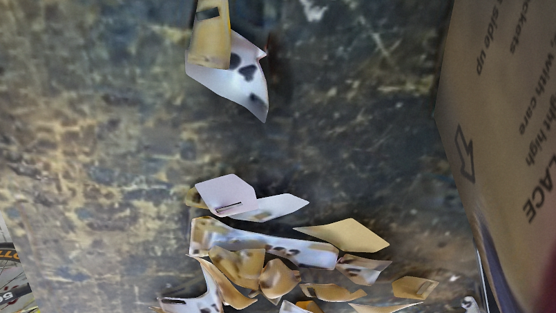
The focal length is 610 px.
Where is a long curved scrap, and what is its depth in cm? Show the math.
Location: (201, 240)
Edges: (190, 235), (338, 250)
Apparent size = sqrt((338 - 190)^2 + (250 - 235)^2) = 149 px
Physical size: about 7.7 cm
Distance from the camera = focal length * physical size / apparent size = 610 * 7.7 / 149 = 31.5 cm
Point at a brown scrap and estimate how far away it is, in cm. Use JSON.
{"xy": [233, 294], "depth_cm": 31.7}
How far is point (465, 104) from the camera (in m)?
0.217
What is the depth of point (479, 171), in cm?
20.4
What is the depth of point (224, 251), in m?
0.308
